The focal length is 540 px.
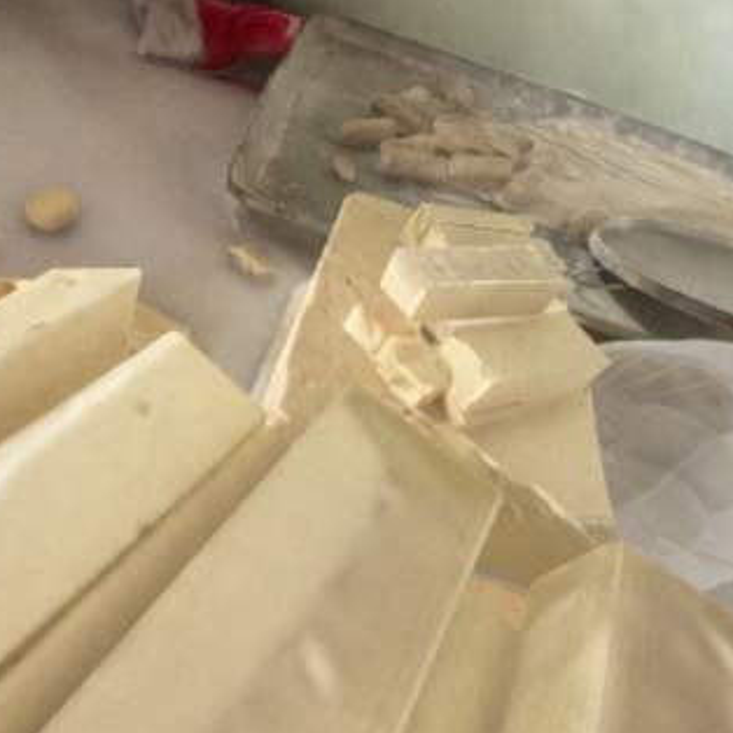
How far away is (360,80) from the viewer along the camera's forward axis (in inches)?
22.36

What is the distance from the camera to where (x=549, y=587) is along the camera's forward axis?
0.053 meters

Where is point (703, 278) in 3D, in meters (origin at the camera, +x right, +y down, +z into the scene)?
(0.249, -0.070, 0.515)

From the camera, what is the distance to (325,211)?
38.7 centimetres

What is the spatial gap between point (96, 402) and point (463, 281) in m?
0.129

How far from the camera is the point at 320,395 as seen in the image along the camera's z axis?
0.165 meters

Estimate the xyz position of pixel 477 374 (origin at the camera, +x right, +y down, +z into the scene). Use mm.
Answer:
(26, 2, 164)

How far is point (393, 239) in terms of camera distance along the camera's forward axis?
0.793ft

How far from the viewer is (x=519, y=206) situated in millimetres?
495

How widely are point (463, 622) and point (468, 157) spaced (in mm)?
478

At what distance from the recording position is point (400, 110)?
0.506m

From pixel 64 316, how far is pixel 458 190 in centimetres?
46.7

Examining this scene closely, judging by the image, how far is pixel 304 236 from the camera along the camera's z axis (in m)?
0.345

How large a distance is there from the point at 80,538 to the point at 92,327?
0.080 feet

